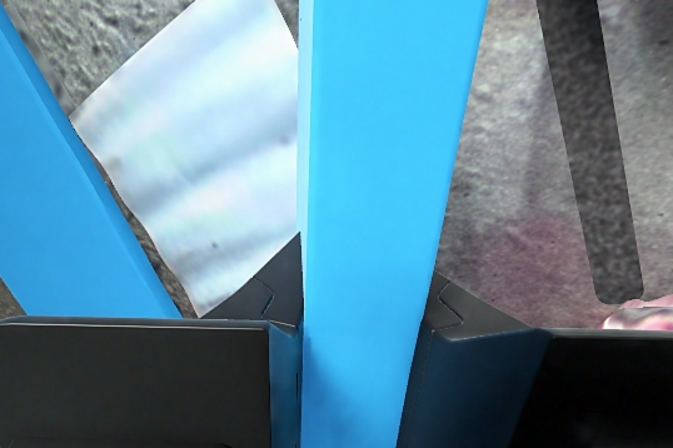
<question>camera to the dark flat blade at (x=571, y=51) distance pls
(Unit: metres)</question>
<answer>0.217 meters</answer>
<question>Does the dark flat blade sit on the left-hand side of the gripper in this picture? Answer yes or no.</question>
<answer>no</answer>
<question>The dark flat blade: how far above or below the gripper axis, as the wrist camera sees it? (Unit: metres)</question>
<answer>up by 0.031 meters</answer>
